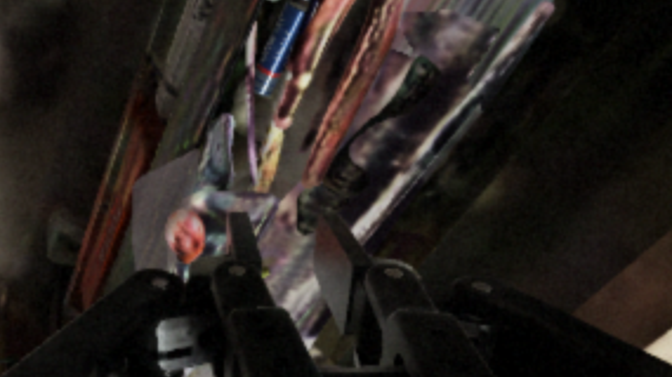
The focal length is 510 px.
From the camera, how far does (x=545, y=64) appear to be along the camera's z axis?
1.273 ft

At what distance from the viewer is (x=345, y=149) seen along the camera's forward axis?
289 mm

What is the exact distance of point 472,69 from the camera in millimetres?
270

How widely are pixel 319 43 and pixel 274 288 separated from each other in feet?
0.524

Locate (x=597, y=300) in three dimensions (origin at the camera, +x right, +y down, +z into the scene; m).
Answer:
(0.073, 0.034, 0.182)

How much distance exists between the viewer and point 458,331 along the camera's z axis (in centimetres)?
10.5

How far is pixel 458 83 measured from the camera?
27.4 cm

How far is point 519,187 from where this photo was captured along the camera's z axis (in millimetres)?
217

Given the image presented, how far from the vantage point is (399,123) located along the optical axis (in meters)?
0.284

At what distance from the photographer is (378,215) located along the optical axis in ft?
0.996

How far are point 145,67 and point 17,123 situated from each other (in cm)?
39.9

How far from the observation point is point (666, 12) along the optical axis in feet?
0.622

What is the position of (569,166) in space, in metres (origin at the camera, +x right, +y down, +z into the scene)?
(0.074, -0.008, 0.204)

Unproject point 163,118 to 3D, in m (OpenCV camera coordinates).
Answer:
(-0.241, -0.096, 0.663)
